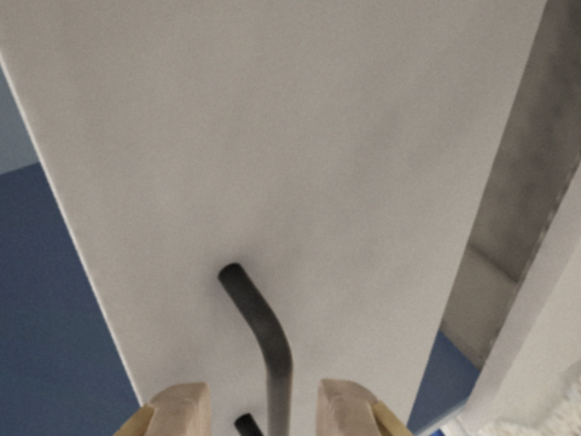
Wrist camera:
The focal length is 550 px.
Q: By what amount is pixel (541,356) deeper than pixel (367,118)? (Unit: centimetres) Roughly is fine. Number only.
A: 29
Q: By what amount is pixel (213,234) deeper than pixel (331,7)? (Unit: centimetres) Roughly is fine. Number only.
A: 2
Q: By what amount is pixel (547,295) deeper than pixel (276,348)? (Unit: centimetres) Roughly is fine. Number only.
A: 20
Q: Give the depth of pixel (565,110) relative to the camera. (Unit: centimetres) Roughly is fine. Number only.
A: 42
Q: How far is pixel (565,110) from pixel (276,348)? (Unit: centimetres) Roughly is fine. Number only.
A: 36
